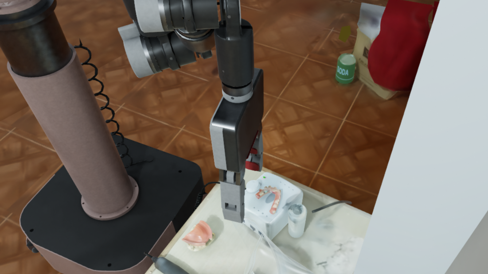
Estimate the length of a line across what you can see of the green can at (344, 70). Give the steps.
Actual size ≈ 15.6 cm
Endpoints: (343, 83), (347, 53)
Apparent size = √((347 - 343)² + (83 - 53)²) = 30 px
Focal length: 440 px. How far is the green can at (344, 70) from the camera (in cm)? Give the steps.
Depth = focal length × actual size / apparent size = 440 × 15.6 / 30 = 228.8 cm
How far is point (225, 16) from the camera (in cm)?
53.1
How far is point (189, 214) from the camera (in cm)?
158.8
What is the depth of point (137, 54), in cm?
72.5
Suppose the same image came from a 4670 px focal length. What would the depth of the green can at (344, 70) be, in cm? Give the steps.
Depth = focal length × actual size / apparent size = 4670 × 15.6 / 30 = 2428.4 cm
